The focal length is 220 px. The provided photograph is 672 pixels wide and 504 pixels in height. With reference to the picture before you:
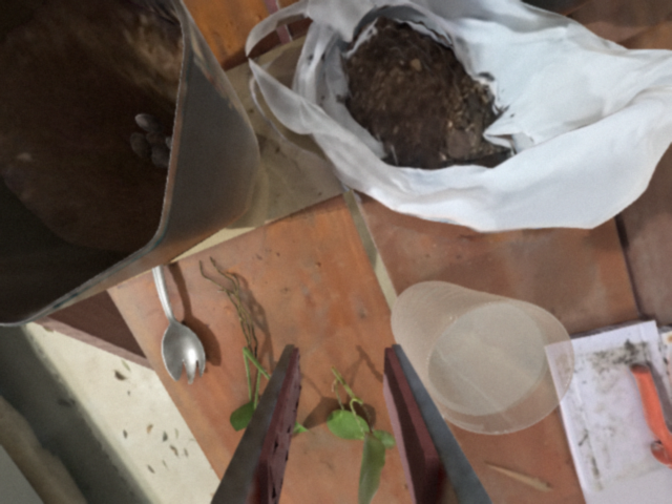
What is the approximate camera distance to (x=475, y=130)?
0.210 meters

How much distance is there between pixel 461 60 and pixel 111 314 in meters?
0.584

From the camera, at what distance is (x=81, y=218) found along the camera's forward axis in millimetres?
153

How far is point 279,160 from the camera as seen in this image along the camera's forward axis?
0.729ft

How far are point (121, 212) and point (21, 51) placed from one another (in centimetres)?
10.1

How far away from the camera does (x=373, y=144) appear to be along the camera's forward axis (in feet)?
0.644

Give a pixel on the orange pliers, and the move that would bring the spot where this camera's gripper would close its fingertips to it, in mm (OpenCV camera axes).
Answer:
[650, 415], offset (339, 128, 149)

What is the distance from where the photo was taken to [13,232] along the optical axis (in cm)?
13.4

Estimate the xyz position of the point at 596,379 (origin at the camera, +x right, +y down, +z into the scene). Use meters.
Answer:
(0.289, 0.141, 0.246)

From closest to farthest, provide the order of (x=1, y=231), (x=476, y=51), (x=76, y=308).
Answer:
(x=1, y=231) < (x=476, y=51) < (x=76, y=308)

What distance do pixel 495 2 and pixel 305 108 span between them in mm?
156

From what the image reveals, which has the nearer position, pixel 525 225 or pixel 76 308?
pixel 525 225

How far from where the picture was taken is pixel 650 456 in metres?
0.260

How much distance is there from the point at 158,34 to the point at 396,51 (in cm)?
16.1

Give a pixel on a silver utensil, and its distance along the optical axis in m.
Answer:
(173,338), 0.251 m

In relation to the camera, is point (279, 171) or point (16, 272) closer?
point (16, 272)

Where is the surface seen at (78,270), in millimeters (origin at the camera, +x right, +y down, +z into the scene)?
(-150, 11, 130)

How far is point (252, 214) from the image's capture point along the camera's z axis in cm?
23.1

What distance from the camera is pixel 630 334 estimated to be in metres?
0.238
